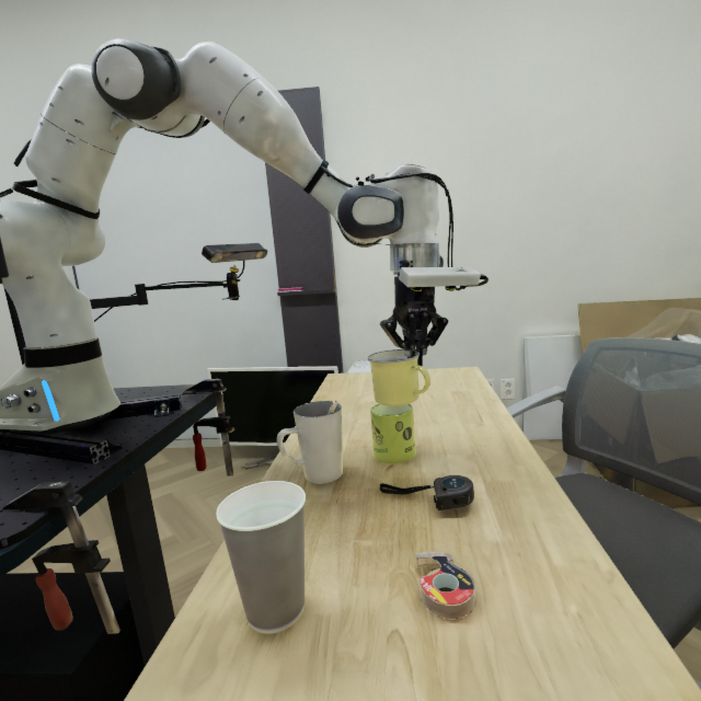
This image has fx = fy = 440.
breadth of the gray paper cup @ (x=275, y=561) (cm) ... 7.7
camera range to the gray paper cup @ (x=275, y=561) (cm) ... 43.8
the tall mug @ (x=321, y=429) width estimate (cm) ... 11.3
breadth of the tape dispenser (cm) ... 6.1
